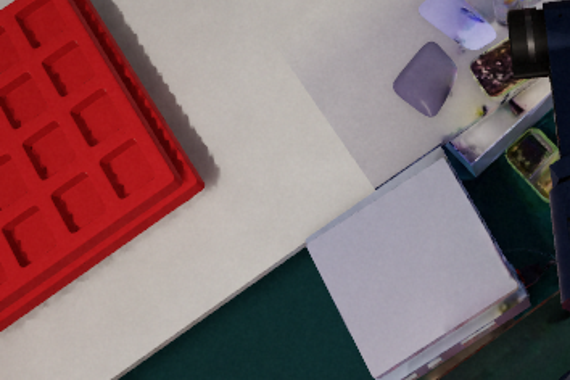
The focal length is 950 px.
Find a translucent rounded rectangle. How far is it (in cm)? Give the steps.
Pixel: (446, 20)
Endpoints: (446, 33), (471, 8)
Apparent span = sqrt((471 - 446)^2 + (33 - 8)^2) = 35 px
Physical span ≈ 4.8 cm
Depth = focal length * physical span / apparent span = 950 * 4.8 / 35 = 130.3 cm
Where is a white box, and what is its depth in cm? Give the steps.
Pixel: (413, 235)
Endpoints: (371, 193), (471, 344)
Apparent span = sqrt((471 - 371)^2 + (344 - 193)^2) = 181 px
Physical span ≈ 22.5 cm
Depth = focal length * physical span / apparent span = 950 * 22.5 / 181 = 118.1 cm
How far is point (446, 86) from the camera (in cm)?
124.4
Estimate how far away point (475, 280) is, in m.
1.121
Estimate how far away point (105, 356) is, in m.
1.223
